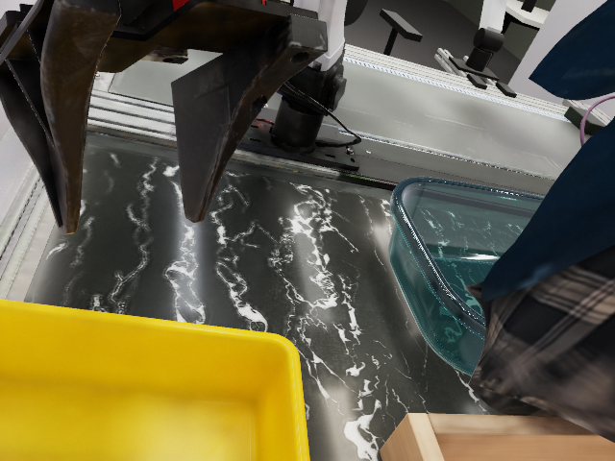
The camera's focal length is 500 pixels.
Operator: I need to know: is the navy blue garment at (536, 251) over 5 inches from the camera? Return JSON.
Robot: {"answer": true}
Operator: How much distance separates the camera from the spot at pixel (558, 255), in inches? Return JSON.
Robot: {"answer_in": 13}
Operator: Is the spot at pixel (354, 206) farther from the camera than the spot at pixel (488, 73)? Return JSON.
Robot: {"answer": false}
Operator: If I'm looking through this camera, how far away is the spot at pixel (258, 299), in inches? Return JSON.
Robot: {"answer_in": 18}
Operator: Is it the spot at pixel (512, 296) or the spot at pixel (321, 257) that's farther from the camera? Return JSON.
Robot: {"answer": "spot at pixel (321, 257)"}
